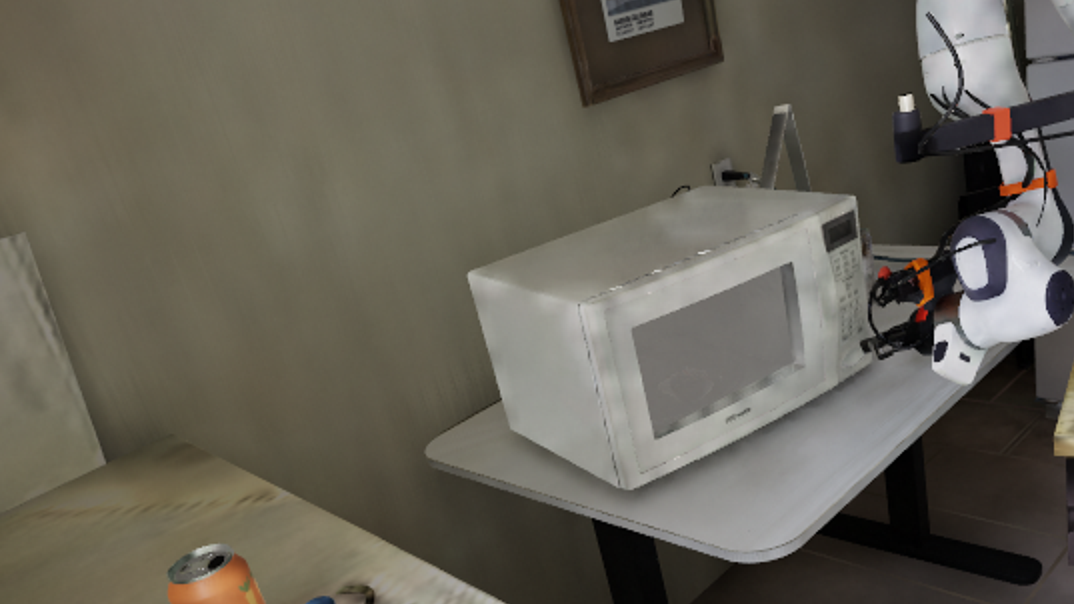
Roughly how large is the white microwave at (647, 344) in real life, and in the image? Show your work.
True size ≈ 63.6 cm
Edge pixels: (502, 397), (863, 266)
Size in the image = √((863 − 502)² + (397 − 266)²) = 384 px
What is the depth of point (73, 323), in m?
1.334
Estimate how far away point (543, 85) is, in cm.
182.3
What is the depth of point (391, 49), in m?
1.585
